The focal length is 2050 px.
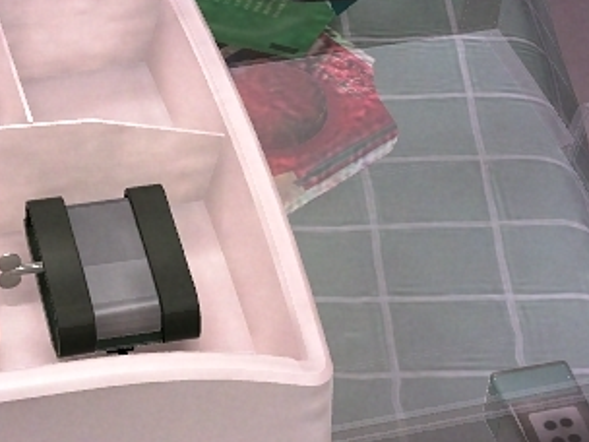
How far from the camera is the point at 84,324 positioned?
46.6 centimetres

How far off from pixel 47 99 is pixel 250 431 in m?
0.14

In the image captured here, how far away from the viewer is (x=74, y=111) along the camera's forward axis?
55.2cm

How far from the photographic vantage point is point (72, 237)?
484mm

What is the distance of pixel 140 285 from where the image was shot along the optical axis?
1.557 feet

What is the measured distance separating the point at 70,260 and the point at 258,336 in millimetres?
49

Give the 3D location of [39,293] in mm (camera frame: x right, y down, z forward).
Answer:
(-61, 17, 489)

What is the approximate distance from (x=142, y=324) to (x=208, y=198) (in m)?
0.06

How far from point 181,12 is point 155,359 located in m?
0.14

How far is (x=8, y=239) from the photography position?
1.689 ft

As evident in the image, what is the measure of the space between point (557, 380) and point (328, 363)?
0.338 ft

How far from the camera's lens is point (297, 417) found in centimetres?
45.7

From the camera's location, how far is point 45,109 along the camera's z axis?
21.73 inches

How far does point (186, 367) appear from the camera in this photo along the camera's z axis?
17.21 inches

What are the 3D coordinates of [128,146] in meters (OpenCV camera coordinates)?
(-0.041, -0.019, 0.509)

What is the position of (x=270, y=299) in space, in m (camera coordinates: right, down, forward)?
(-0.006, 0.019, 0.484)

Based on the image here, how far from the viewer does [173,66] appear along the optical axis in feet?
1.80

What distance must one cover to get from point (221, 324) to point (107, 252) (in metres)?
0.04
